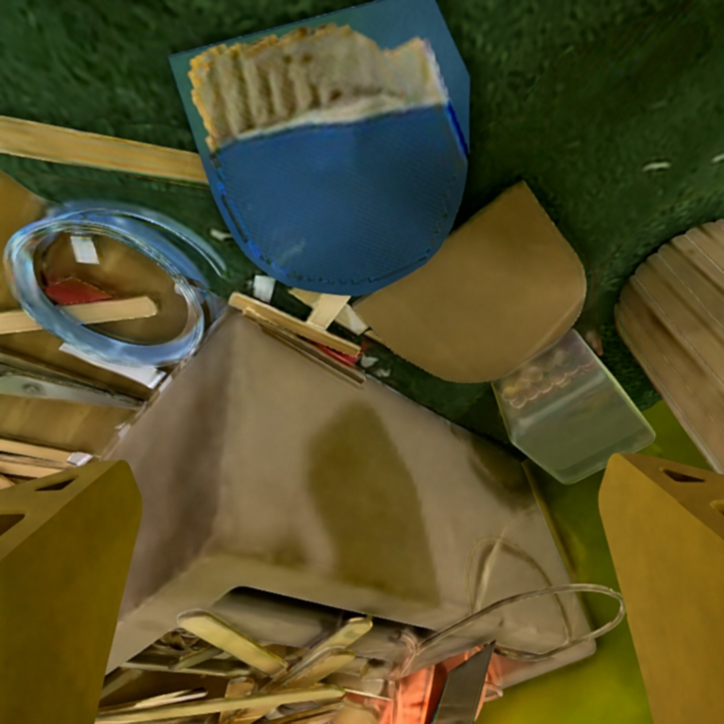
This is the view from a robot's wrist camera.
Operator: Looking at this photo, is the short stick at (278, 319) farther from the camera than the craft stick at (23, 132)? Yes or no?
Robot: Yes.
Operator: Looking at this photo, is the spot at pixel (310, 530) farther from the camera than the spot at pixel (419, 397)? Yes or no?
Robot: No.
Operator: Looking at this photo, is the spot at pixel (307, 671) farther from the camera than the spot at pixel (576, 631)? Yes or no?
Robot: No.
Operator: Looking at this photo, is the spot at pixel (403, 561) farther from the camera than the spot at pixel (433, 713)? Yes or no?
Robot: No.
Operator: Give me the depth of the spot at pixel (383, 311). Tell me briefly.
Robot: Somewhere near 18.8 centimeters.
Operator: Please compute the straight-line distance between the craft stick at (23, 132) and the spot at pixel (307, 671). Tell me briefly.
Robot: Around 18.5 centimeters, point to point.
